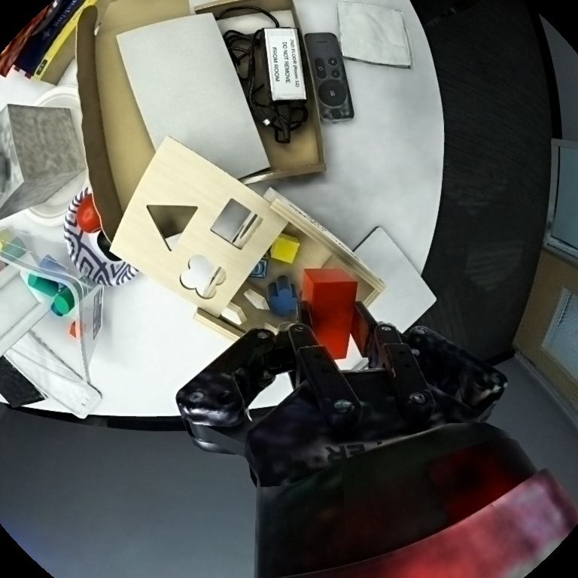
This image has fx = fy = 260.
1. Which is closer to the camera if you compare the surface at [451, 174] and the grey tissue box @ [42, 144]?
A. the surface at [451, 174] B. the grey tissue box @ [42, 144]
B
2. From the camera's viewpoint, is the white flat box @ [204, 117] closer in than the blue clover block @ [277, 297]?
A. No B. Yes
B
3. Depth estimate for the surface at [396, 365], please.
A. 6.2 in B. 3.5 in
B
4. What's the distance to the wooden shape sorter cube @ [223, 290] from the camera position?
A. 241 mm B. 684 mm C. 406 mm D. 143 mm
A
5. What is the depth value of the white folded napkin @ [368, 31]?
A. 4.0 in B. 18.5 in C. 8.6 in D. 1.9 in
C
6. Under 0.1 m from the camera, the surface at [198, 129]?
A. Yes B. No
B
